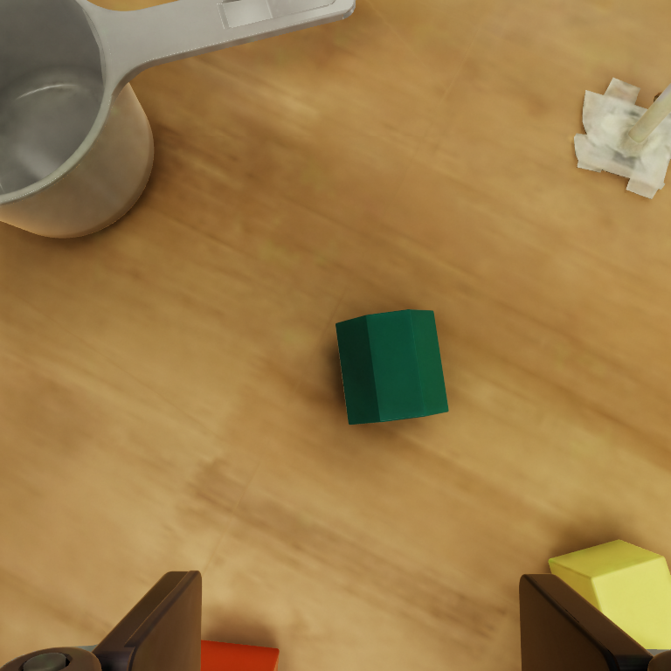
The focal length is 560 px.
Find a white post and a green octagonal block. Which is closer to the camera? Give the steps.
White post: pixel (629, 138), depth ≈ 23.6 cm
Green octagonal block: pixel (397, 352), depth ≈ 19.7 cm
Compare the depths: 19.7 < 23.6
Closer to the camera: green octagonal block
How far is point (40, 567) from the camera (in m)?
0.226
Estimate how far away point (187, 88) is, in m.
0.249
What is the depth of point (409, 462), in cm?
22.9
